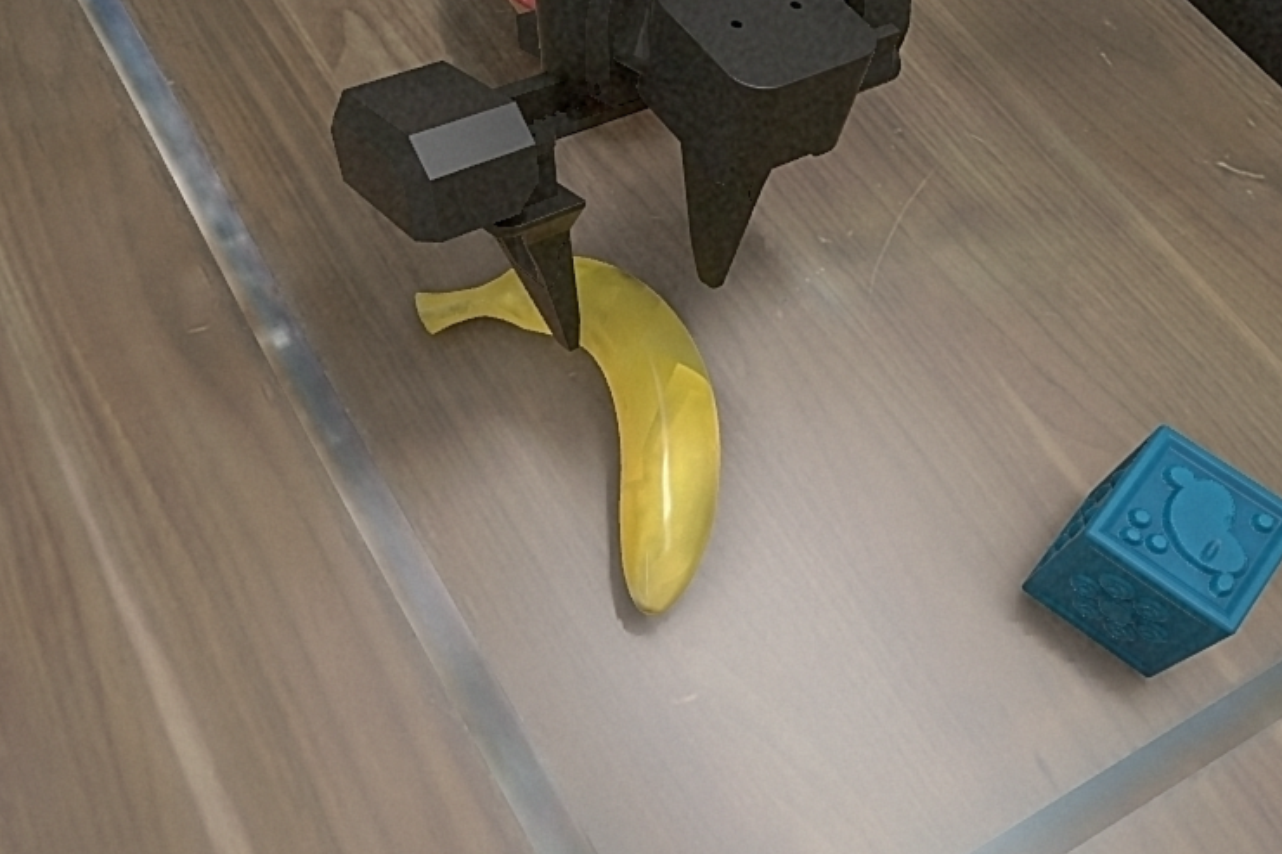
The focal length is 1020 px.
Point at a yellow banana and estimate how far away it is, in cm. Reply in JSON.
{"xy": [676, 517], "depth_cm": 36.1}
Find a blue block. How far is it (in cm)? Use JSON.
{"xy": [1173, 569], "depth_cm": 33.1}
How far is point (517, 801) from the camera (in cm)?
35.5
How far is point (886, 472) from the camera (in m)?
0.404
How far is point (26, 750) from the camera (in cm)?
36.1
